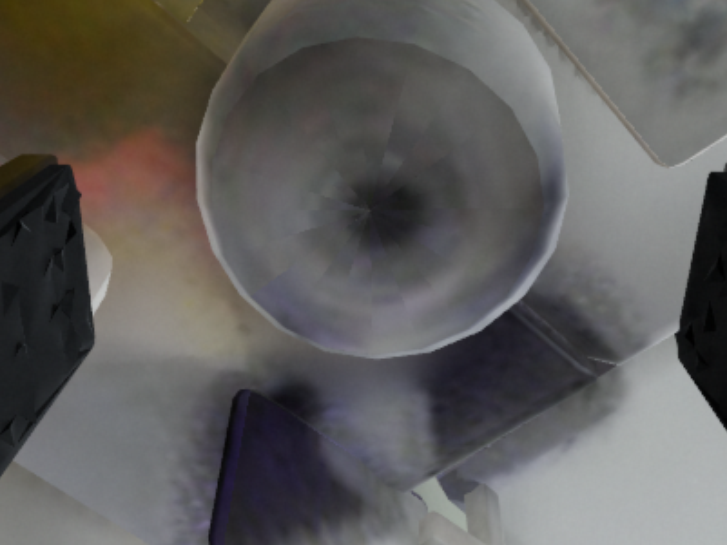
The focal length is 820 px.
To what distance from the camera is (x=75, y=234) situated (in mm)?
88

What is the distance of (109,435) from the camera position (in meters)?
0.16

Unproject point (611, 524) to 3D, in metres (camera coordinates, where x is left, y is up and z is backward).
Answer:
(-0.055, -0.056, -0.182)

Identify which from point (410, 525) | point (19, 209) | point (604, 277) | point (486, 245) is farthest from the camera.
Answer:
point (410, 525)

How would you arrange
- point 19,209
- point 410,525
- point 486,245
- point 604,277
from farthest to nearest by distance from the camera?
1. point 410,525
2. point 604,277
3. point 486,245
4. point 19,209

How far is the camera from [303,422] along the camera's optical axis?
5.98 inches

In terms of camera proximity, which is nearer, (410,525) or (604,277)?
(604,277)

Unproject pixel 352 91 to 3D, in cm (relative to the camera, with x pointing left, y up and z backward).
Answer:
(0.1, 2.0, -9.1)

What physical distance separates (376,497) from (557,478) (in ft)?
0.13

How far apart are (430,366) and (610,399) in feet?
0.13

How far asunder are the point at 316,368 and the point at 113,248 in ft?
0.14

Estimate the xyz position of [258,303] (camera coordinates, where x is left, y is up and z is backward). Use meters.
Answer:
(0.014, -0.004, -0.106)

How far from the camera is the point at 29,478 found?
17.8 cm

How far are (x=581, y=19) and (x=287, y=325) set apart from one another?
0.190 ft

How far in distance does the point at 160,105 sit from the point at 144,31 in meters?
0.01

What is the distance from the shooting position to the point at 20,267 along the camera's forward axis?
76mm

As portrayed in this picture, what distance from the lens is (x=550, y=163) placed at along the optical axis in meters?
0.09

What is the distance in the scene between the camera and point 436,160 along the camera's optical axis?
0.09 m

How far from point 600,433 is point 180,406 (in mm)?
83

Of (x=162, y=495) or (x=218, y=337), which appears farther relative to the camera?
(x=162, y=495)

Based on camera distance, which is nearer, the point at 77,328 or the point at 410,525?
the point at 77,328

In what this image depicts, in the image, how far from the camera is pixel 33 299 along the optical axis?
78mm

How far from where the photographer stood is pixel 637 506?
7.05 inches
